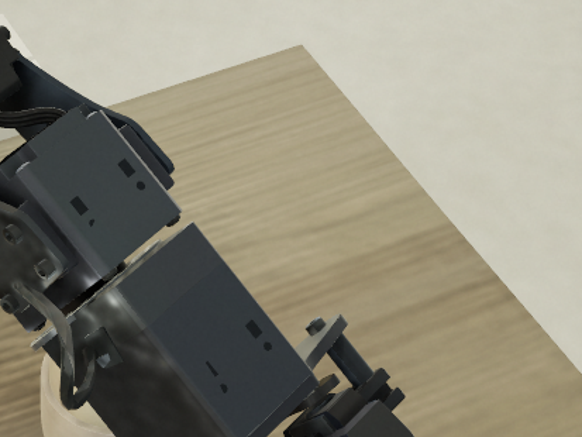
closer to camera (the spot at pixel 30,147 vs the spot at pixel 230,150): the spot at pixel 30,147
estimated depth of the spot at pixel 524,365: 59.8 cm
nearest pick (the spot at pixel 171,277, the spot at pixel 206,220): the spot at pixel 171,277
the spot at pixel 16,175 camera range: 39.2 cm
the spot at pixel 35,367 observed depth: 58.7 cm
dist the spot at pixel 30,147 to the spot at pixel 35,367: 20.6 cm
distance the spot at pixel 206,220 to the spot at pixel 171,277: 24.1 cm
